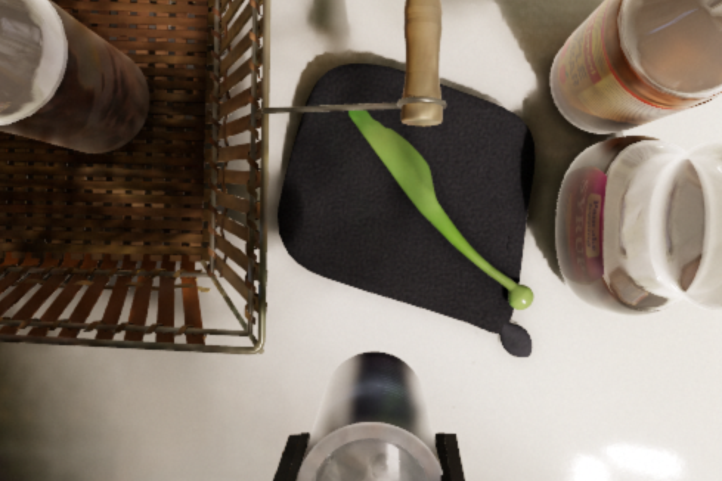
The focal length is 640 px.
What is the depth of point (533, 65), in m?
0.406
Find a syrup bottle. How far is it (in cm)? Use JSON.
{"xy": [629, 226], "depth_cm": 29.7}
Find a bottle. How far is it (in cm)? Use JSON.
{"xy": [662, 11], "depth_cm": 26.6}
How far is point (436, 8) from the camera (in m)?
0.288
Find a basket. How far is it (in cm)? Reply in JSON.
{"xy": [425, 19], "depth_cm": 28.6}
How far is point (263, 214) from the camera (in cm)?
30.9
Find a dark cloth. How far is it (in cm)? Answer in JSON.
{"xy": [369, 232], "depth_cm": 39.4}
